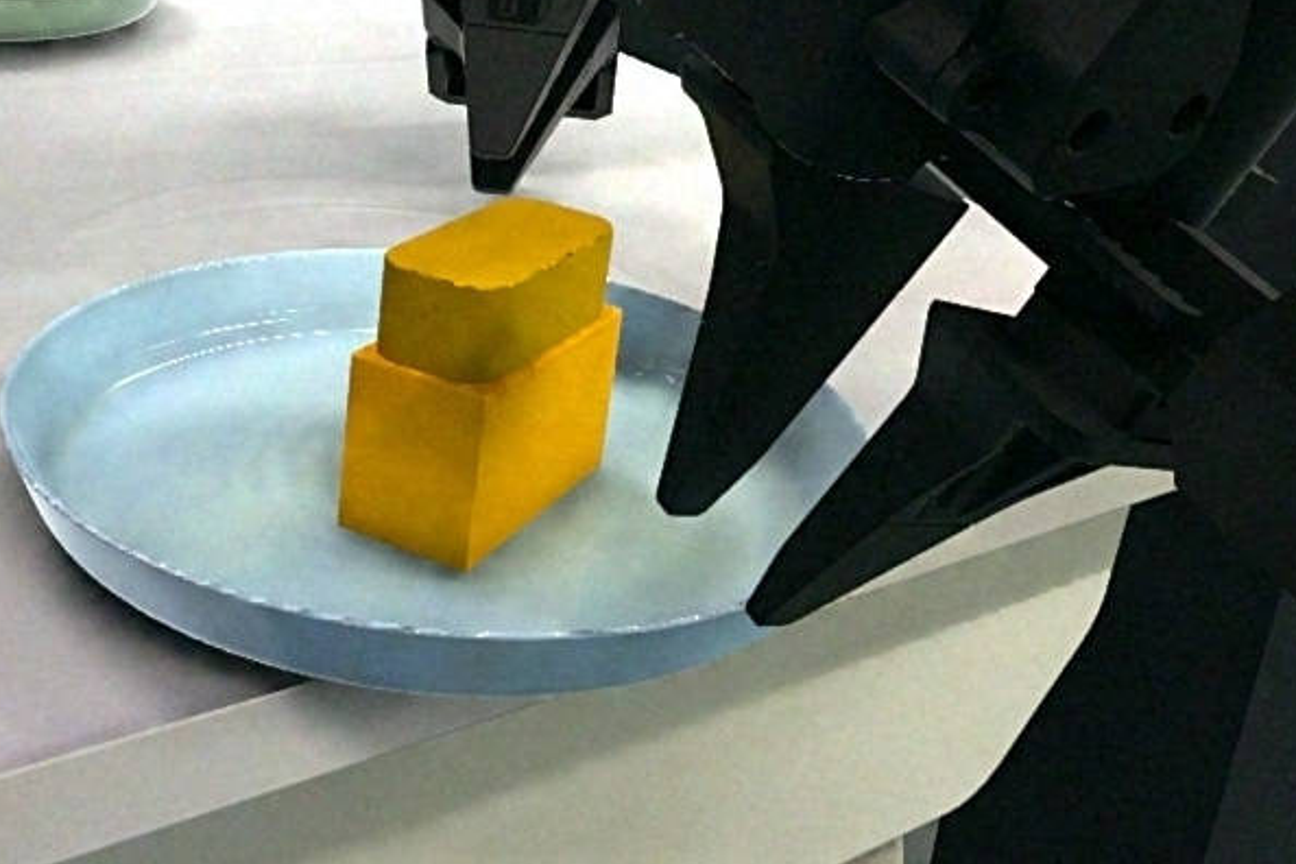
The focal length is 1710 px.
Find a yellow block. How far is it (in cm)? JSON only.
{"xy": [529, 343], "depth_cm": 33.7}
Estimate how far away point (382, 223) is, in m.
0.538
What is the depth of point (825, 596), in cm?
28.5
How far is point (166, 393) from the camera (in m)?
0.393
